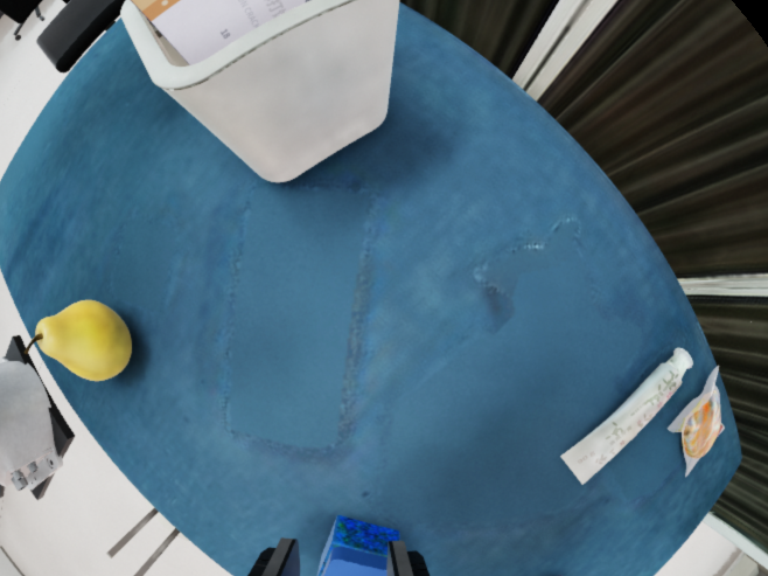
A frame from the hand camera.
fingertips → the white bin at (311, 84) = 23.9 cm
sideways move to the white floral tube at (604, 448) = right 25.1 cm
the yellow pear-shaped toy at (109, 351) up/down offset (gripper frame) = up 9.0 cm
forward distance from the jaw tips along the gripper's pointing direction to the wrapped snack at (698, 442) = 12.9 cm
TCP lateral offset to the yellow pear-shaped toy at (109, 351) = left 21.5 cm
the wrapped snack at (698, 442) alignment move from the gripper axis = right 40.8 cm, then down 2.5 cm
